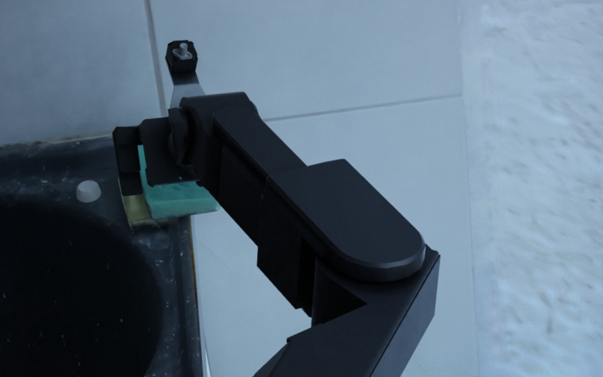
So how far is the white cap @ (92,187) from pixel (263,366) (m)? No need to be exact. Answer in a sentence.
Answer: The 3D distance between the white cap @ (92,187) and pixel (263,366) comes to 0.7 meters.
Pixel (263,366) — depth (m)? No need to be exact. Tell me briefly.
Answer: The depth at pixel (263,366) is 1.8 meters.
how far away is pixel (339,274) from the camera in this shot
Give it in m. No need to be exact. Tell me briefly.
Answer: The distance from the camera to pixel (339,274) is 1.9 meters.
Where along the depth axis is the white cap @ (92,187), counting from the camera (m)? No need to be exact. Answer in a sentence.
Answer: The z-distance from the camera to the white cap @ (92,187) is 2.4 meters.
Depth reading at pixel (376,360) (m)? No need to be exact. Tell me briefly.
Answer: The camera is separated from pixel (376,360) by 1.8 meters.
